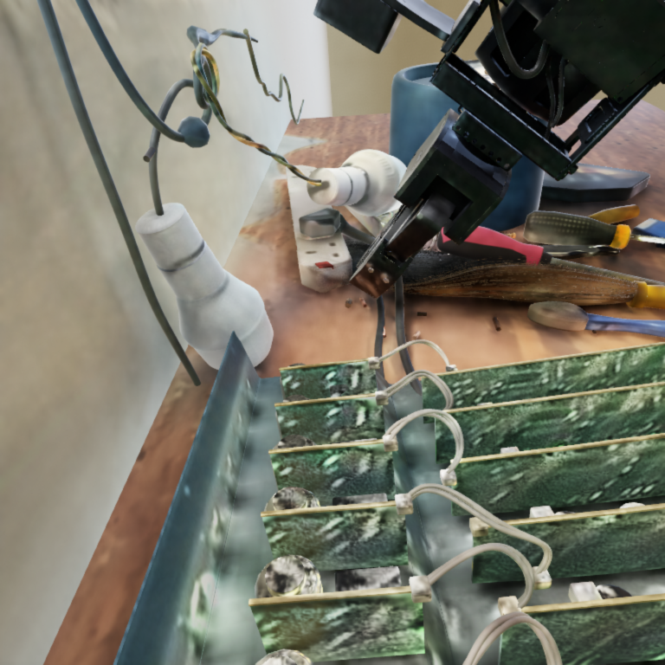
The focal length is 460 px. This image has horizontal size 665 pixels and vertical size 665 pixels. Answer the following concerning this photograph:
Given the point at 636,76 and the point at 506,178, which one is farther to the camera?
the point at 506,178

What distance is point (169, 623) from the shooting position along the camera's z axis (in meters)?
0.155

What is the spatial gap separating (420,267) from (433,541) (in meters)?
0.263

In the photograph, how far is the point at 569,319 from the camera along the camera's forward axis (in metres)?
0.351

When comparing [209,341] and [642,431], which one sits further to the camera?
[209,341]

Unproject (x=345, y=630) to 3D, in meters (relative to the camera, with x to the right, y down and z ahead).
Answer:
(0.004, 0.097, 0.149)

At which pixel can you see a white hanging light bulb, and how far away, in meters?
(198, 292), 0.288 meters

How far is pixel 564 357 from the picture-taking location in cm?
25.7

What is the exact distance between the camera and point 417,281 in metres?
0.407

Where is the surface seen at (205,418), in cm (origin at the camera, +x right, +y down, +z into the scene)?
(-6.3, 4.3, 22.6)

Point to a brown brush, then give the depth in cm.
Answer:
(554, 286), 36.5 cm

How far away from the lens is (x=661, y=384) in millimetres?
227

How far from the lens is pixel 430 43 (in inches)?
76.26

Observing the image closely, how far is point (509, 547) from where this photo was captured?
0.152 m

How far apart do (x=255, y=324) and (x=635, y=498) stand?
23.4 cm

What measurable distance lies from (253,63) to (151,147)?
20.7cm

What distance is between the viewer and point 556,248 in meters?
0.450

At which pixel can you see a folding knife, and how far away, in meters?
(571, 251), 0.444 meters

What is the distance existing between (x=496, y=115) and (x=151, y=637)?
0.290 m
